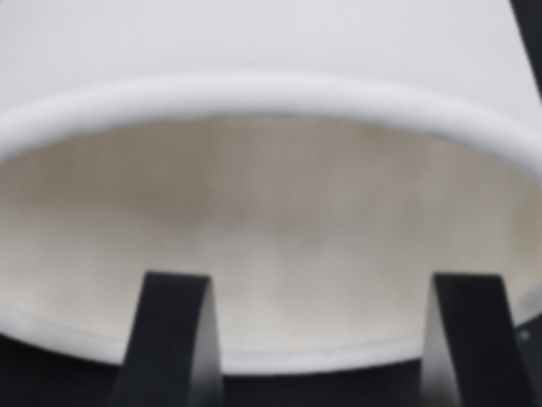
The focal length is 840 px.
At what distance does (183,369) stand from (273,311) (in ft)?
0.268

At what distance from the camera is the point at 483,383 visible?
0.227 ft

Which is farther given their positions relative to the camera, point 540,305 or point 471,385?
point 540,305

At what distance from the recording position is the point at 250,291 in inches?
6.09

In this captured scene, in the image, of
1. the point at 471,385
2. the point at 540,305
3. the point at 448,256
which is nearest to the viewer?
the point at 471,385

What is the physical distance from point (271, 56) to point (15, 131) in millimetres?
25

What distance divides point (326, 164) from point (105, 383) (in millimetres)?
58

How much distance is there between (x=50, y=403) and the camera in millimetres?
152

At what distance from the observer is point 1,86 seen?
0.297 feet

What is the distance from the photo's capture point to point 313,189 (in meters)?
0.161

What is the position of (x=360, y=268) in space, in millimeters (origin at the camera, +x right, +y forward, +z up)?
(16, 152, -12)

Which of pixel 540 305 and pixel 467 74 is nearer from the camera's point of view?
pixel 467 74

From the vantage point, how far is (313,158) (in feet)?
0.534

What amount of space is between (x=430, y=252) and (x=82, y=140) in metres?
0.063

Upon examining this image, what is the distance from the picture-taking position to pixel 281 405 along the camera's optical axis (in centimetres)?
15.1

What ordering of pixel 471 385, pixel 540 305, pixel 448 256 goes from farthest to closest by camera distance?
pixel 448 256 > pixel 540 305 > pixel 471 385

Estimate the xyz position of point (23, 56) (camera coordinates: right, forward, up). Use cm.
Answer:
(-2.6, 9.0, 1.5)

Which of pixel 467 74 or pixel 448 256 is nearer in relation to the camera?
pixel 467 74

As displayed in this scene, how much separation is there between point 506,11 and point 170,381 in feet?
0.210

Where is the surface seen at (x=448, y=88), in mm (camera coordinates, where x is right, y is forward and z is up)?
(18, 83, 11)

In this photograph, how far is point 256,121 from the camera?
0.548ft

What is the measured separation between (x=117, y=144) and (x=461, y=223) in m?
0.063

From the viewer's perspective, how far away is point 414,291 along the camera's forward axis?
0.145 meters
